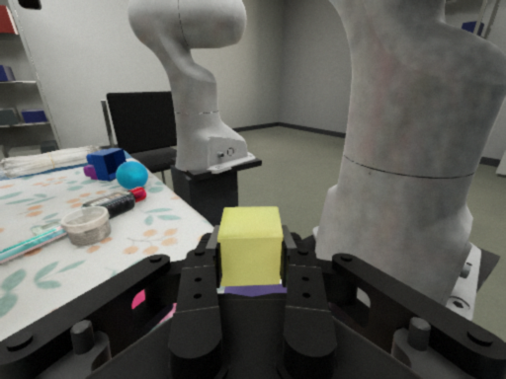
In the photo, the clear round container @ (86, 235) is found to the left of the gripper.
The gap between the jaw tips and the blue ball is about 16.9 inches.
The axial distance from the jaws to the clear round container @ (86, 235) is 7.1 inches.
